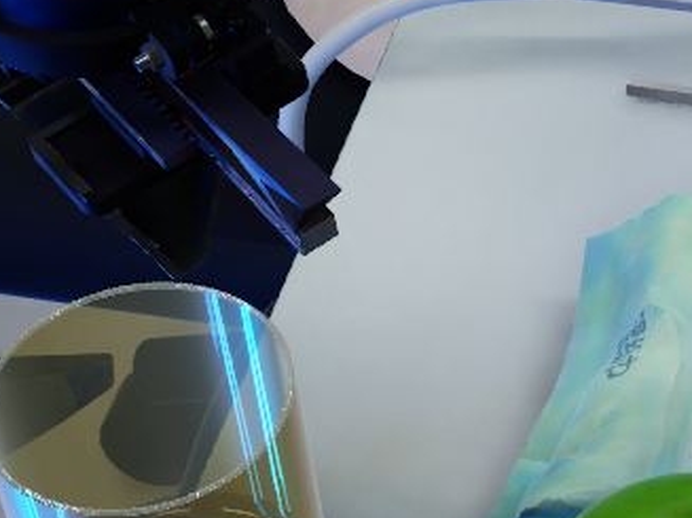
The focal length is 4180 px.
Prompt: What's the camera depth reading for the spot at pixel (578, 322)? Round it.
Response: about 116 centimeters

Prompt: The clear cup at (100, 451) is how far from the camera? Round it.
Response: about 107 centimeters

Prompt: Does the spot at pixel (66, 85) lie farther from the camera than the spot at pixel (576, 144)? Yes or no?
Response: no

Prompt: What distance is the spot at pixel (570, 45) from the camera at? Round it.
Response: about 128 centimeters

Prompt: Calculate the distance from the spot at pixel (576, 66) to the clear cup at (100, 451). Round it.
Response: about 26 centimeters

Prompt: Range to the spot at pixel (576, 66)? Round it.
Response: about 127 centimeters

Prompt: What is the depth value of the spot at pixel (597, 34)? Round it.
Response: about 128 centimeters

